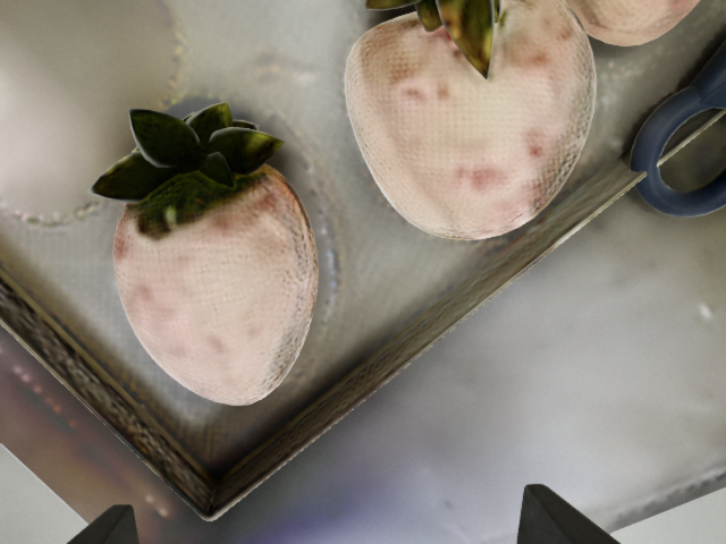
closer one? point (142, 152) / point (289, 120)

Point (142, 152)

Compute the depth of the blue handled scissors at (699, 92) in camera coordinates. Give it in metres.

~0.188 metres

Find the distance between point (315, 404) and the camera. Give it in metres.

~0.221 metres

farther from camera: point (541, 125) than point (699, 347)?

No

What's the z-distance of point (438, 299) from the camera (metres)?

~0.216 metres

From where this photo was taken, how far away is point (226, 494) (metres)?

~0.218 metres

